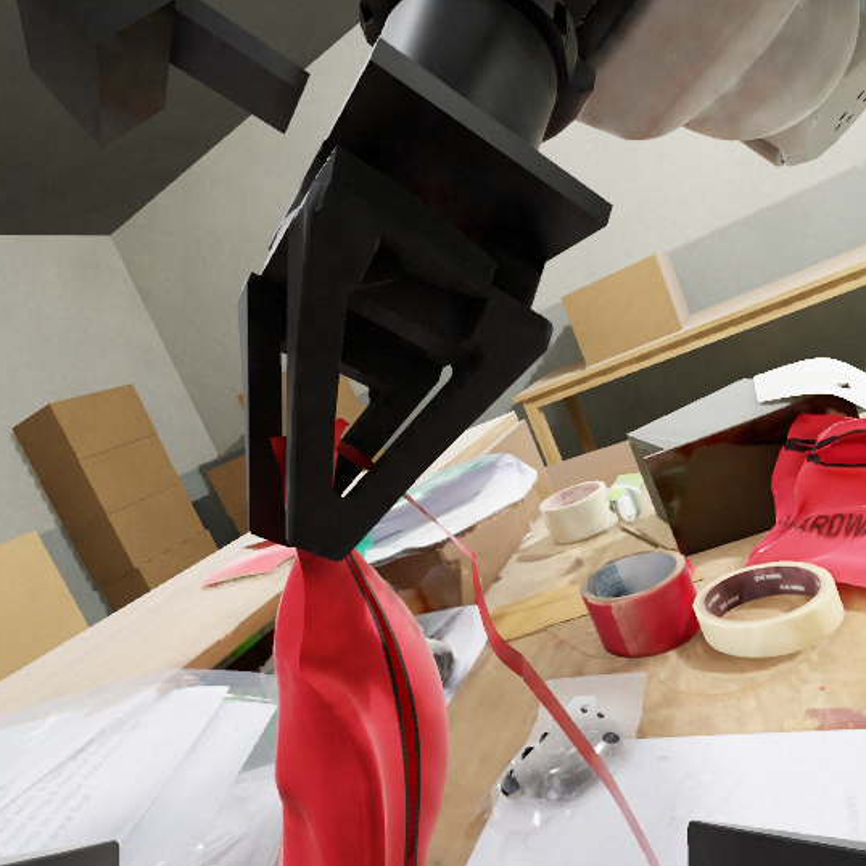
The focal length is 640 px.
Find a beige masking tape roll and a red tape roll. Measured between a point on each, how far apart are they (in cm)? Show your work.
Beige masking tape roll: at (813, 578), depth: about 46.6 cm
Red tape roll: at (638, 599), depth: about 48.3 cm
Difference across the image: about 12.4 cm
Depth difference = 48.3 - 46.6 = 1.7 cm
Distance = sqrt(difference across the image^2 + depth difference^2) = sqrt(12.4^2 + 1.7^2) = 12.5 cm
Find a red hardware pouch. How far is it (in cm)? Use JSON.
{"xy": [837, 525], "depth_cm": 49.5}
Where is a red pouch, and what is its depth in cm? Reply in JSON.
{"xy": [335, 705], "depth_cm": 14.1}
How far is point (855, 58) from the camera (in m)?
0.419
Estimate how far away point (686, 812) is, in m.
0.338
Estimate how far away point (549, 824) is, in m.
0.371
